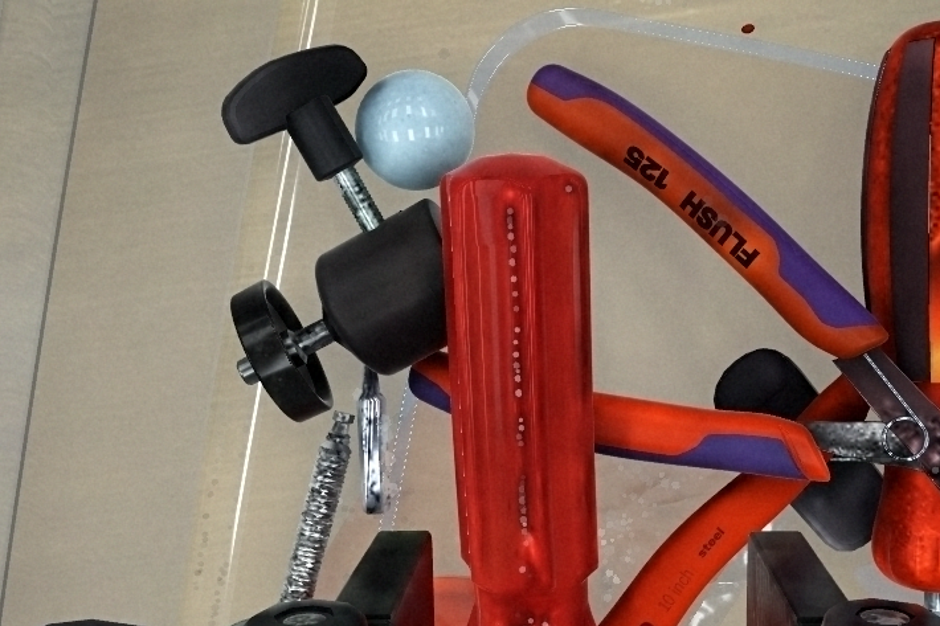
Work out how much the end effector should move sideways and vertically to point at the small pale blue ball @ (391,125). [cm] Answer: The offset is 3.9cm to the left and 6.9cm up.
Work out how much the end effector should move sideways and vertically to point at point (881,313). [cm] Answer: The offset is 5.8cm to the right and 3.3cm up.
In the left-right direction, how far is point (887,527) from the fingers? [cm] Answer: 6.1cm to the right to line up with point (887,527).
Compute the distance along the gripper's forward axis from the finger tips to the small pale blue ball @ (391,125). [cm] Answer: 7.7cm ahead.
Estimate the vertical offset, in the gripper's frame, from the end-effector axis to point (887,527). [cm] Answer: The gripper's vertical error to point (887,527), expressed in its own frame, is 1.1cm down.
